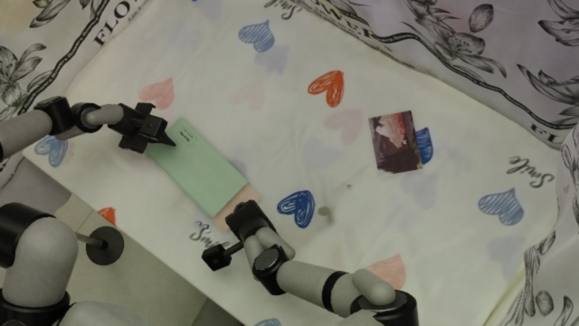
The distance from the camera to the flat green rectangle at x=204, y=176 is 1.37 meters.
The camera sees pixel x=383, y=260 at a depth of 1.28 meters.
From the viewpoint of this photo, pixel x=303, y=168 is 1.35 meters away.
The 3D distance between pixel x=149, y=273 and the flat green rectangle at x=204, y=176 comes to 0.85 meters.
Relative to the camera, pixel x=405, y=29 sits at a depth of 1.23 meters.
Measured from the camera, the farther of pixel x=261, y=113 and pixel x=149, y=273 is pixel x=149, y=273.
Checking pixel x=329, y=82 against pixel x=493, y=325, the one with less depth is pixel x=493, y=325.
